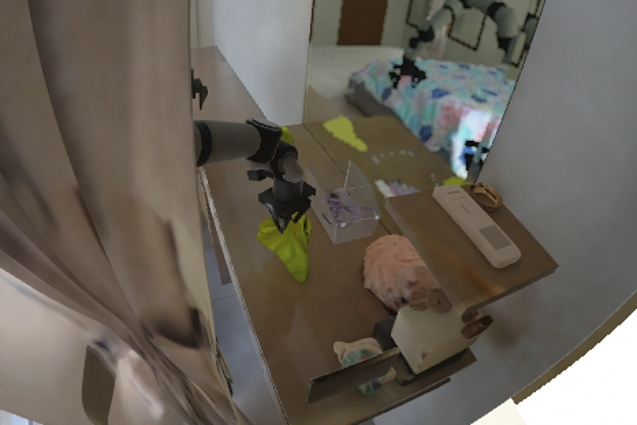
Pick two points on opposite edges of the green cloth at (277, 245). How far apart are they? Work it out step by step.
Real size ≈ 9.6 cm
Endpoints: (261, 244), (305, 247)
Size in the image = √((305 − 261)² + (247 − 244)²) = 44 px
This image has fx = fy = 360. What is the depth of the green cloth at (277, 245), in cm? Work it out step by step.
Depth = focal length × real size / size in the image = 360 × 9.6 / 44 = 78.5 cm
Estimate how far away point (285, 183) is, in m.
0.639
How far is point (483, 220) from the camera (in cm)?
46.8
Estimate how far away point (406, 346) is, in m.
0.619
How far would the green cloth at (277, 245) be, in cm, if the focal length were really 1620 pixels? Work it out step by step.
Depth = focal length × real size / size in the image = 1620 × 9.6 / 44 = 353.5 cm
